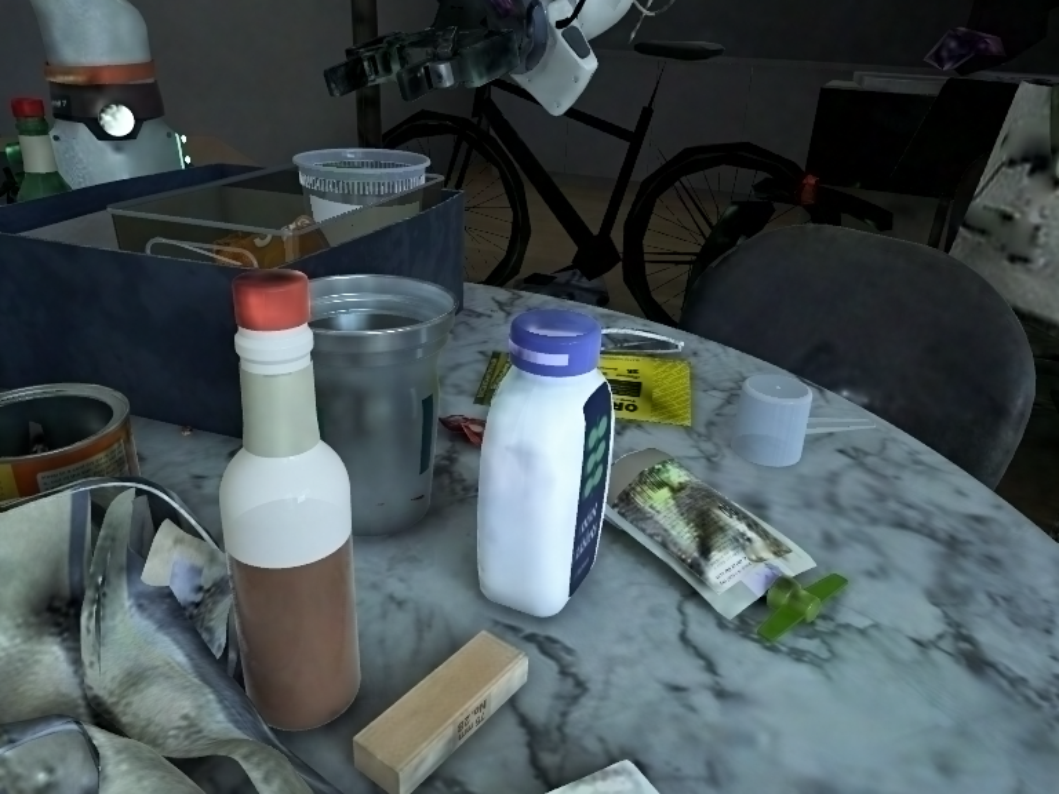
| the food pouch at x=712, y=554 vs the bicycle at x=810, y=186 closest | The food pouch |
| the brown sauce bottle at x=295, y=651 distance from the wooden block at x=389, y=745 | 48 mm |
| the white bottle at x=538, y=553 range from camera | 347 mm |
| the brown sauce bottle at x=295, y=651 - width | 44 mm |
